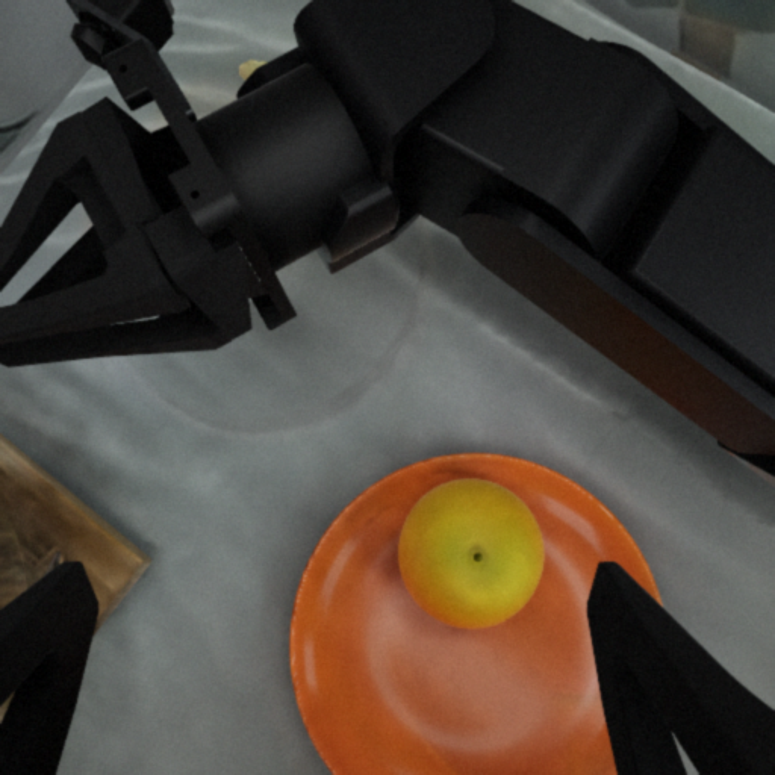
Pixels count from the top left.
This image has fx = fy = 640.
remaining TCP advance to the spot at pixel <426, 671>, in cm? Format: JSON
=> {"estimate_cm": 12.2}
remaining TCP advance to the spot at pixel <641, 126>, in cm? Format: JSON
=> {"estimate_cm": 14.0}
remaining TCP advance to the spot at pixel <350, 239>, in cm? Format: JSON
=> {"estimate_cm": 13.5}
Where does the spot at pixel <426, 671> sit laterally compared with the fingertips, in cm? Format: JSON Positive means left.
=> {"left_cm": -3.0}
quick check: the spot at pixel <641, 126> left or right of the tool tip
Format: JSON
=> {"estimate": "right"}
